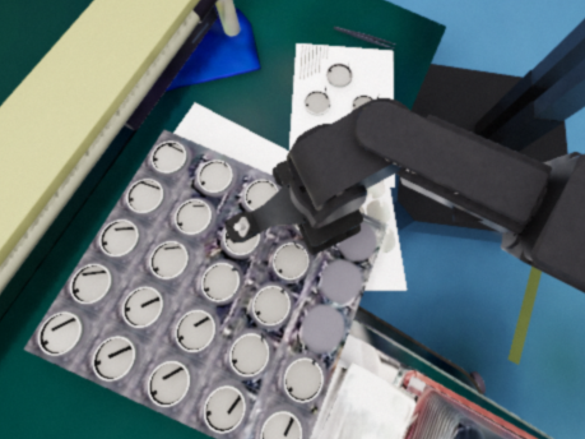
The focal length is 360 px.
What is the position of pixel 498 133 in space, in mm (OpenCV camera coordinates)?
(632, -261, 999)

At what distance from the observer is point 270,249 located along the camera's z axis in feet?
1.685

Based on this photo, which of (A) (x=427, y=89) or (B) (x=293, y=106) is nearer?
(B) (x=293, y=106)

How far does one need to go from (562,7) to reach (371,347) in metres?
1.898

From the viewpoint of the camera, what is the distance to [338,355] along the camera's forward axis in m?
0.487

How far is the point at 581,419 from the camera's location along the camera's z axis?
1.234 metres

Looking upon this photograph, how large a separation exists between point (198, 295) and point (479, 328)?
116.5 centimetres

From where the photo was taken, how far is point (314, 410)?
47.9cm

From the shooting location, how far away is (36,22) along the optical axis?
0.685 metres

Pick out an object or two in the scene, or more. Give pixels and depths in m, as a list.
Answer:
- clear tray [333,271]: 0.506 m

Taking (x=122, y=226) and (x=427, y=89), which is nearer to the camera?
(x=122, y=226)

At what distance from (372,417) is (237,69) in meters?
0.693

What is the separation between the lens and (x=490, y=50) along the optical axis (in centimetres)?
148.4

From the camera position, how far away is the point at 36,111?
0.473 m

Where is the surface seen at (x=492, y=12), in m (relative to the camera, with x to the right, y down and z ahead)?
(0.977, -1.007, 1.518)

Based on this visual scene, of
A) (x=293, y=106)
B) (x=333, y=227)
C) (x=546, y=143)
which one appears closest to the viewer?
(x=333, y=227)

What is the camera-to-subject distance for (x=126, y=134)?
638 millimetres

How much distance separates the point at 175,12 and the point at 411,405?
0.786 metres
